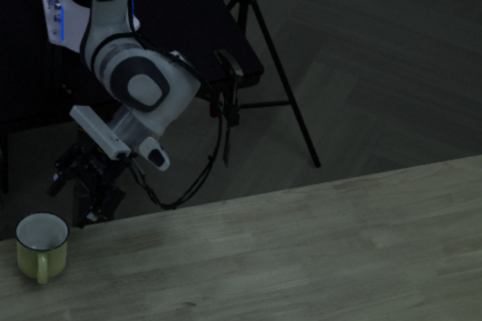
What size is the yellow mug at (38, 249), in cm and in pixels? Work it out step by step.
Physical span ≈ 12.0 cm
Endpoints: (35, 278), (44, 212)
Span in pixels = sqrt((44 - 35)^2 + (278 - 212)^2) = 67 px
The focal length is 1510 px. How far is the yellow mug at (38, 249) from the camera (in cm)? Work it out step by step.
Depth = focal length * physical span / span in pixels = 1510 * 12.0 / 67 = 270.4 cm
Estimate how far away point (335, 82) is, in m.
4.239
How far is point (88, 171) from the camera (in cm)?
265.8
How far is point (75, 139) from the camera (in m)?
3.987
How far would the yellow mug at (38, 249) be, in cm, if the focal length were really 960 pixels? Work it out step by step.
Depth = focal length * physical span / span in pixels = 960 * 12.0 / 67 = 171.9 cm
